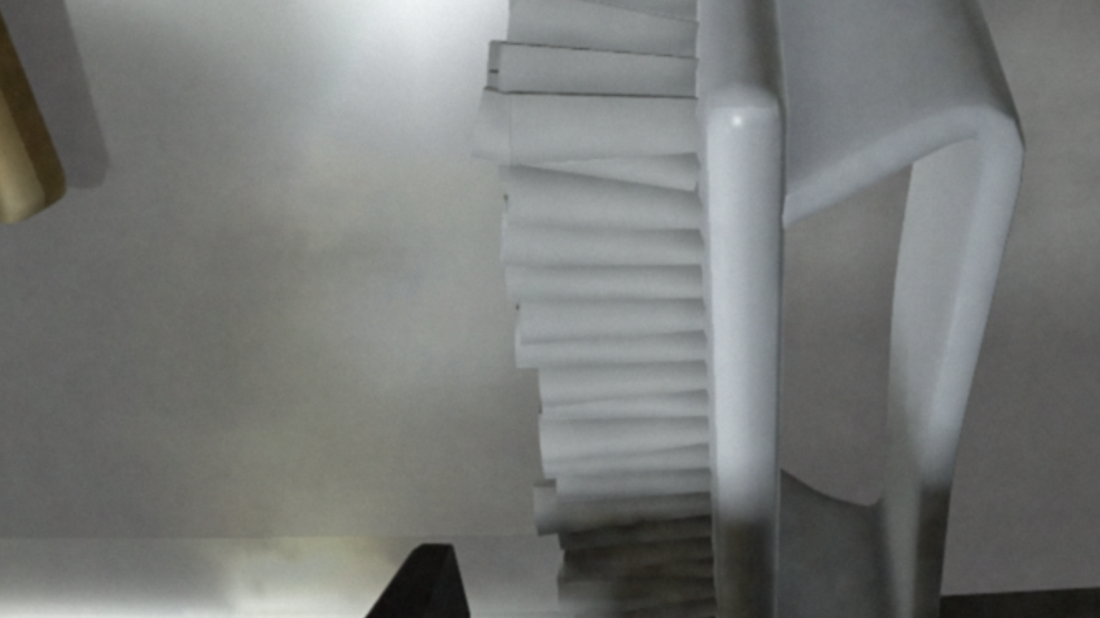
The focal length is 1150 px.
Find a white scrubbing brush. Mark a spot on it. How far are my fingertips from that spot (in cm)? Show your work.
Where the fingertips would meet: pixel (804, 576), depth ≈ 10.8 cm
White scrubbing brush: pixel (653, 287), depth ≈ 8.3 cm
Ahead = object depth - fingertip depth = 8.3 - 10.8 = -2.5 cm
Right of the fingertips ≈ -1.3 cm
Down from the fingertips ≈ -2.9 cm
Straight-line distance = √(ahead² + right² + down²) = √((-2.5)² + (-1.3)² + (-2.9)²) = 4.0 cm
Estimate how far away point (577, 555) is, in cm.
10.4
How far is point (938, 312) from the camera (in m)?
0.10
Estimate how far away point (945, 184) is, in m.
0.09
